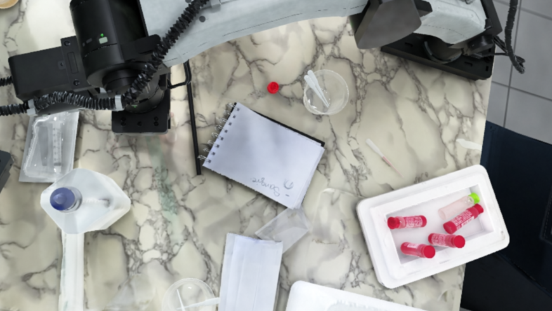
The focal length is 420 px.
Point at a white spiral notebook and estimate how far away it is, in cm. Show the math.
Position in the image: (275, 145)
Edge pixels: (219, 134), (312, 177)
Apparent span = √((312 − 219)² + (177 − 134)²) = 102 px
Physical span ≈ 15.6 cm
Depth = focal length × physical span / apparent span = 420 × 15.6 / 102 = 64.2 cm
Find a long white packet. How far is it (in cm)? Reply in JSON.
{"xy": [72, 259], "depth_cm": 57.6}
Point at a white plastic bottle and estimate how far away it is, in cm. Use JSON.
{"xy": [84, 203], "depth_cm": 43.0}
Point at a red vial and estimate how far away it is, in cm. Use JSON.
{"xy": [410, 223], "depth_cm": 63.0}
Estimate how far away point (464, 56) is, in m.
0.709
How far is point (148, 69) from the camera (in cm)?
32.7
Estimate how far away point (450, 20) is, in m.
0.495
